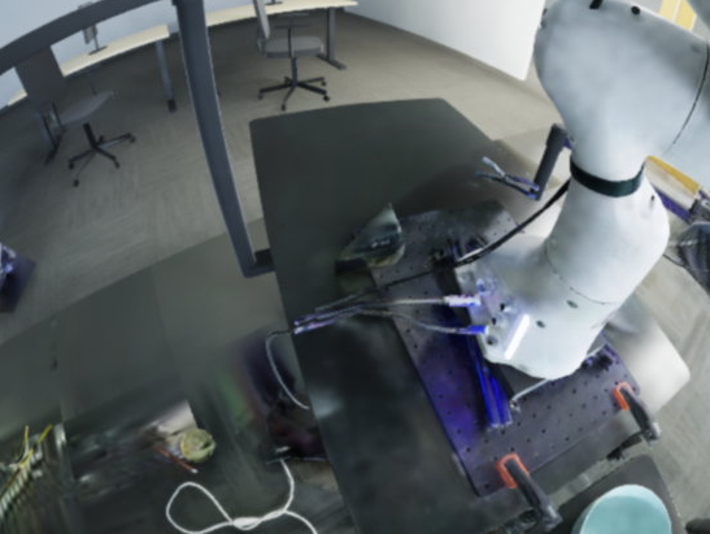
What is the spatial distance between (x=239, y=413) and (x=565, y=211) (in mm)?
1195

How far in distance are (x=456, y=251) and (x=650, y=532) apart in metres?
0.55

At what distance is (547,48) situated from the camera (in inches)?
7.68

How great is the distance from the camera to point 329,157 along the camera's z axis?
77.6 centimetres

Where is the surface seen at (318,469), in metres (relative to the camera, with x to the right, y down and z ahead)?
(-0.130, 0.649, 1.031)

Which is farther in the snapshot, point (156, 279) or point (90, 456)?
point (156, 279)

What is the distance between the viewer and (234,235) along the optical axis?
530 millimetres

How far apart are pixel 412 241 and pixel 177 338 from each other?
1.17m

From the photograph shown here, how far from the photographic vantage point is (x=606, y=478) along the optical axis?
0.38 meters

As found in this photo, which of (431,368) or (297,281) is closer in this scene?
(431,368)

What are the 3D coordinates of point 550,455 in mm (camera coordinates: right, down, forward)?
(236, 235, 354)

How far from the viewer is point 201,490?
961 mm

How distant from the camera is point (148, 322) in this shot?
138.1 cm

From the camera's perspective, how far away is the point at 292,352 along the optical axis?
4.307 feet

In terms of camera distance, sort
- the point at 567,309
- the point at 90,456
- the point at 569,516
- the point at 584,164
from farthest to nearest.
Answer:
1. the point at 90,456
2. the point at 569,516
3. the point at 567,309
4. the point at 584,164

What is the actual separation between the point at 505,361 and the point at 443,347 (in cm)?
9.3

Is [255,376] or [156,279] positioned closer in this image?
[255,376]

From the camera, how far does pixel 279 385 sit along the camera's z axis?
122.6 centimetres

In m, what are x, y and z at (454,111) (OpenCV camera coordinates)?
(0.288, -0.463, 0.966)

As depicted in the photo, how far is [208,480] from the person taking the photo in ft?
3.24

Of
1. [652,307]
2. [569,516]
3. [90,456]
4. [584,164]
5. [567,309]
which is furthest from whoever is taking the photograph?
[652,307]

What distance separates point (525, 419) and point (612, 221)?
0.919 feet

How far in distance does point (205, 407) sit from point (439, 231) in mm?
1048
